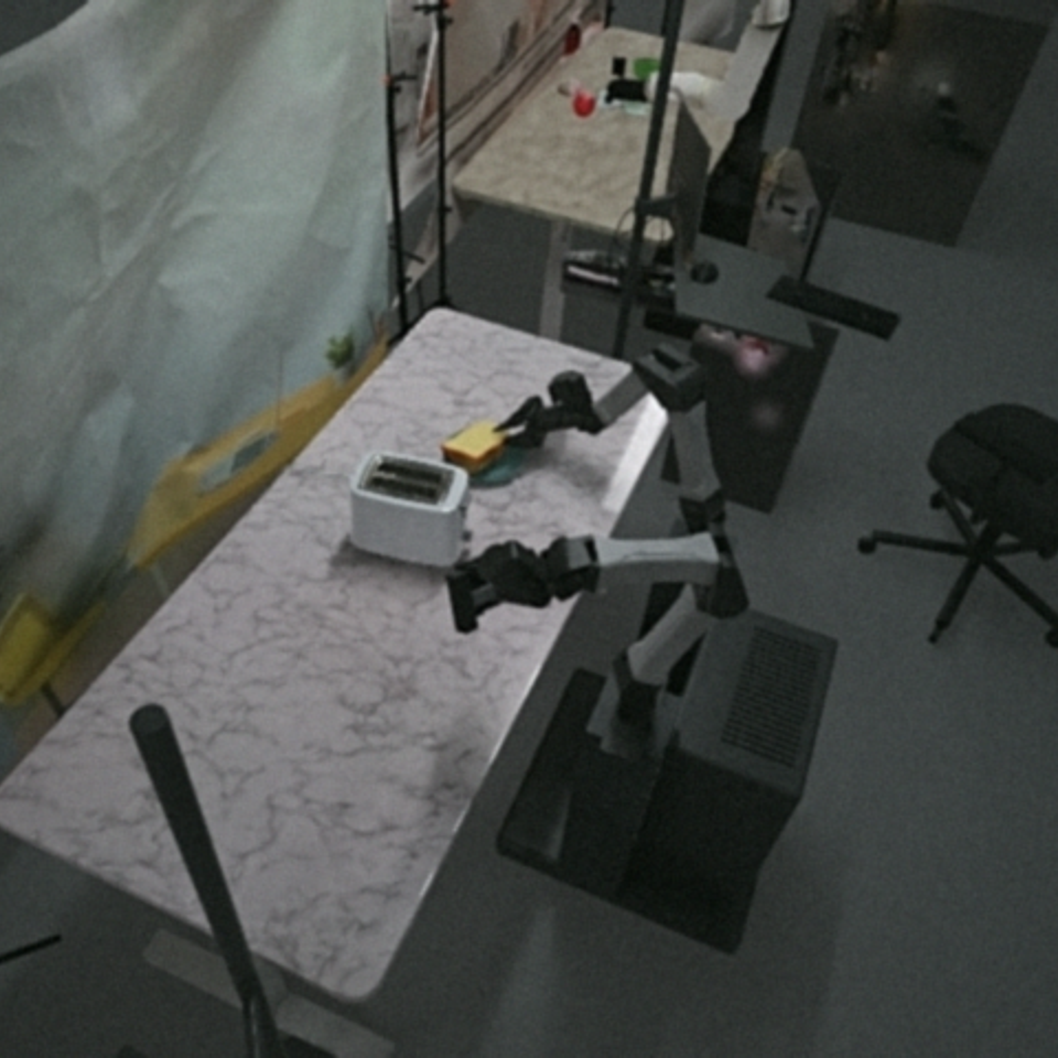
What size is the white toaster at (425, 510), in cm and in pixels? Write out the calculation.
Actual size ≈ 24.5 cm
Endpoints: (350, 498), (469, 518)
Size in pixels = sqrt((469 - 350)^2 + (518 - 498)^2) = 121 px
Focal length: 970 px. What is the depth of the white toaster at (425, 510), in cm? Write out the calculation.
Distance from the camera = focal length * actual size / size in pixels = 970 * 24.5 / 121 = 196.4 cm
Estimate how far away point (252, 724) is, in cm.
169.0
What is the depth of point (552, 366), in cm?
244.4
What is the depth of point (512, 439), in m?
2.16
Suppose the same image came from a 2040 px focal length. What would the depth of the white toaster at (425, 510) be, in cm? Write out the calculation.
Distance from the camera = focal length * actual size / size in pixels = 2040 * 24.5 / 121 = 413.1 cm
